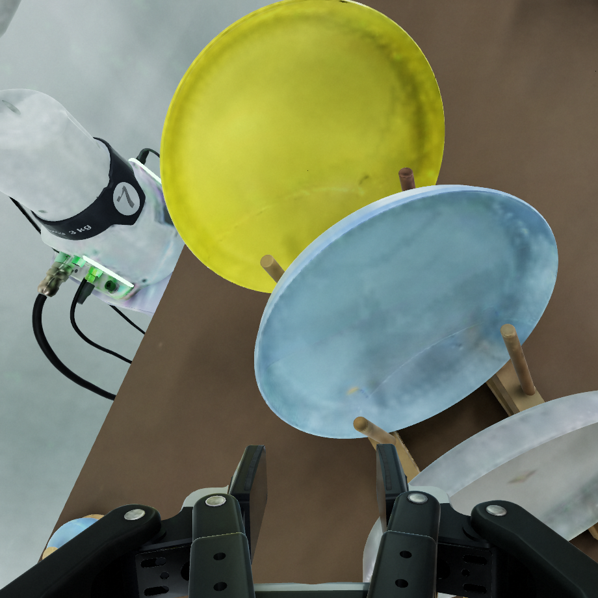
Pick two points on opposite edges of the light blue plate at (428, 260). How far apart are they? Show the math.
Actual size: about 18.2 cm
Opposite edges: (264, 400), (542, 216)
Size in pixels = sqrt((542 - 264)^2 + (400 - 216)^2) = 333 px
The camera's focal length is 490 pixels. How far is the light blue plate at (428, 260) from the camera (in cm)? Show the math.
Depth = focal length * actual size / size in pixels = 490 * 18.2 / 333 = 26.8 cm
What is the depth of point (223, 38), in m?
0.240
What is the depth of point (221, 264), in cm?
32.8
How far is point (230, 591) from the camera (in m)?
0.090
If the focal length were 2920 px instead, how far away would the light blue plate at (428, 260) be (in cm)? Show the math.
Depth = focal length * actual size / size in pixels = 2920 * 18.2 / 333 = 159.6 cm
